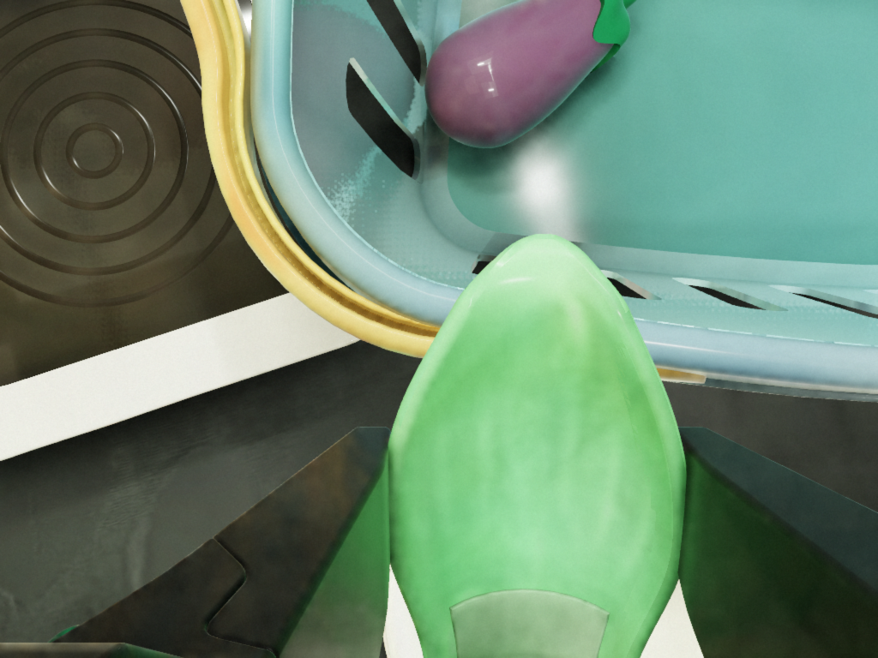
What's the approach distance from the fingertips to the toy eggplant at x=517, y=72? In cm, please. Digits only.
18.0
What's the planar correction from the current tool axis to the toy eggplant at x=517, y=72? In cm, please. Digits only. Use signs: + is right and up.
[1.4, 2.8]
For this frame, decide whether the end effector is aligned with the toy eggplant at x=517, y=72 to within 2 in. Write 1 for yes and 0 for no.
1
